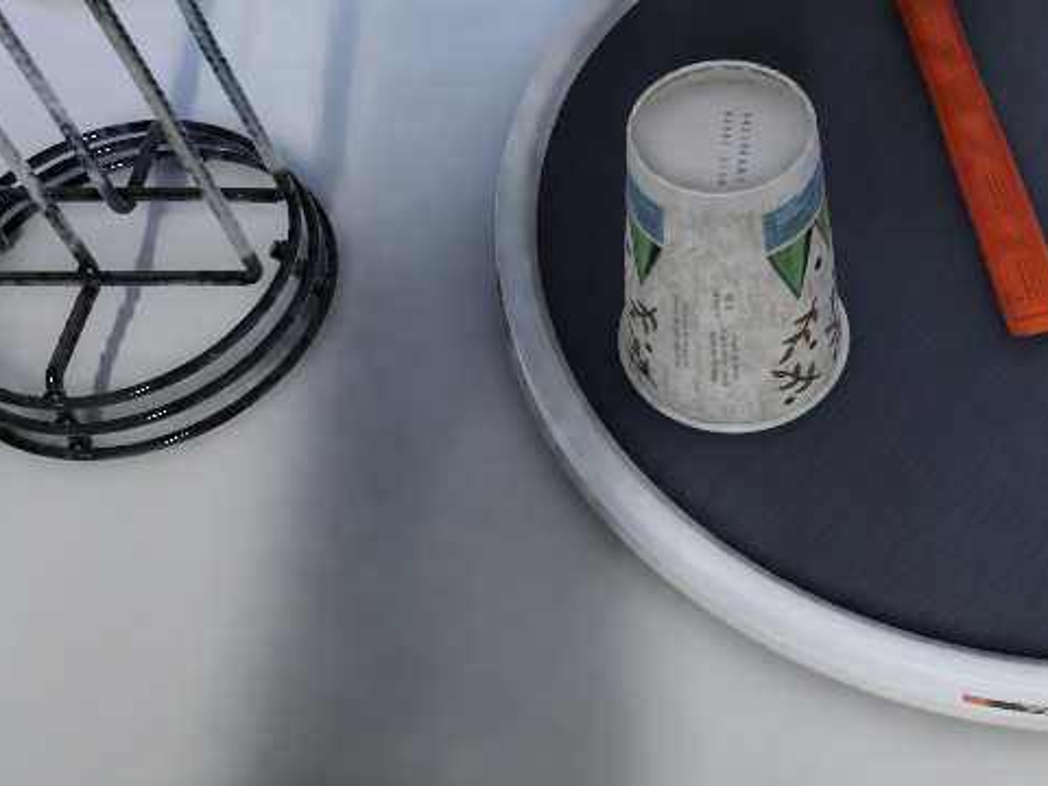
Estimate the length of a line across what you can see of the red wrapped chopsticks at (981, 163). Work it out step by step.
True size ≈ 2.5 cm
Endpoints: (956, 173), (1010, 152)
Size in the image = √((1010 - 956)² + (173 - 152)²) = 58 px
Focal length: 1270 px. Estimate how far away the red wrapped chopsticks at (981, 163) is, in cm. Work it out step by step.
Depth = focal length × true size / size in the image = 1270 × 2.5 / 58 = 54.7 cm
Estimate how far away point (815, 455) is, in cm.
46.1
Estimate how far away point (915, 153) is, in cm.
53.9
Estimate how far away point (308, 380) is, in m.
0.518
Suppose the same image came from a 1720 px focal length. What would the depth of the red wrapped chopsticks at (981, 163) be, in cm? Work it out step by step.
Depth = focal length × true size / size in the image = 1720 × 2.5 / 58 = 74.1 cm
